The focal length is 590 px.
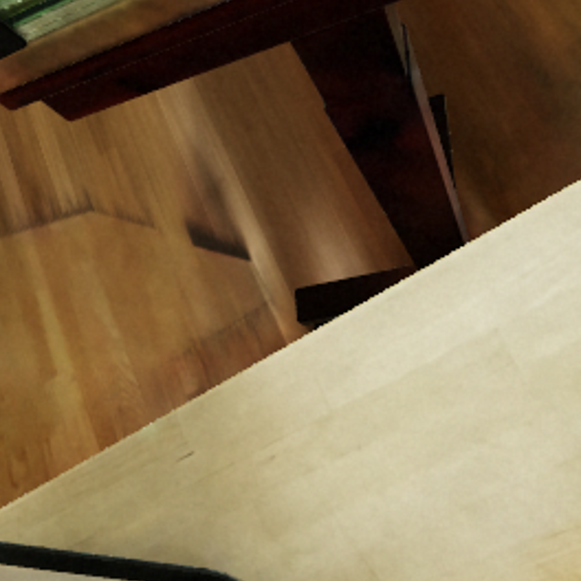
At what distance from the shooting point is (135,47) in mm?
509

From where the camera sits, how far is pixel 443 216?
0.822m

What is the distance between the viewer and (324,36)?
517 mm

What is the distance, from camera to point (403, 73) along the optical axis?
0.564 metres

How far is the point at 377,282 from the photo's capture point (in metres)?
1.175

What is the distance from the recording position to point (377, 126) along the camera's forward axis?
2.056 feet
